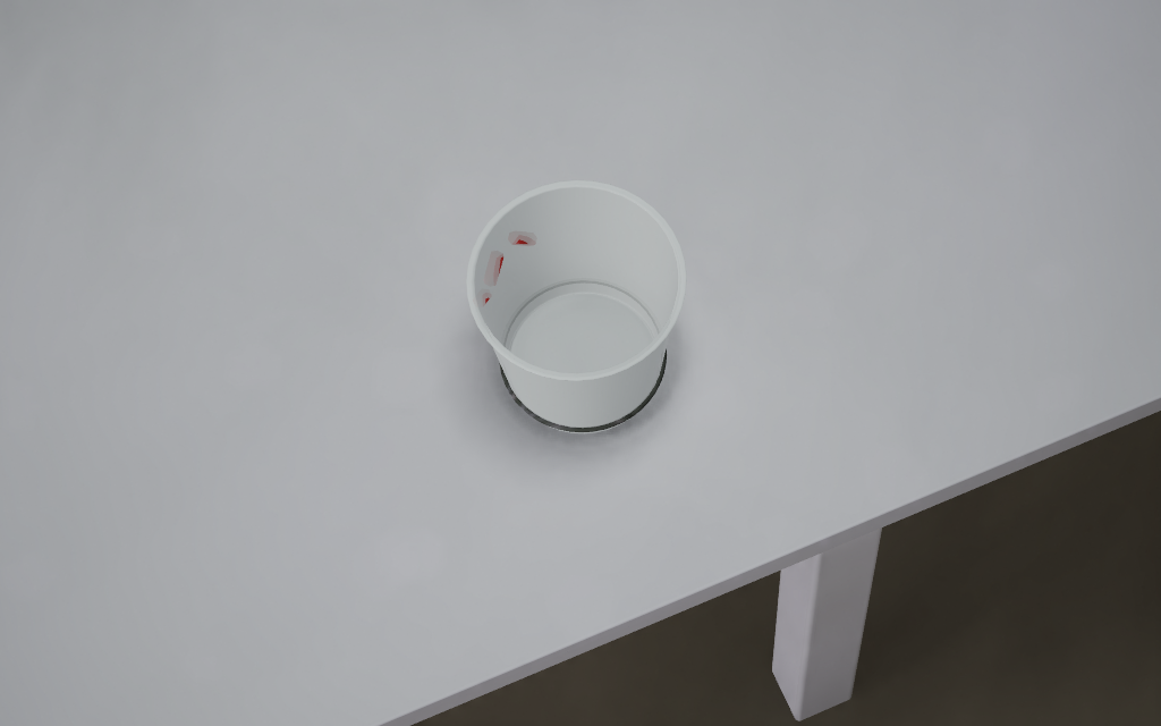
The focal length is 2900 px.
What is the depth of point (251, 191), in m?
1.704
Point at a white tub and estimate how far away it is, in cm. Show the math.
Location: (559, 338)
Opposite edges: (492, 346), (683, 256)
Span in pixels = sqrt((683 - 492)**2 + (346 - 256)**2) = 211 px
Physical span ~ 11.4 cm
Depth = focal length * physical span / span in pixels = 2900 * 11.4 / 211 = 156.7 cm
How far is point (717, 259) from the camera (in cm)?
167.7
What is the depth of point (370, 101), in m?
1.725
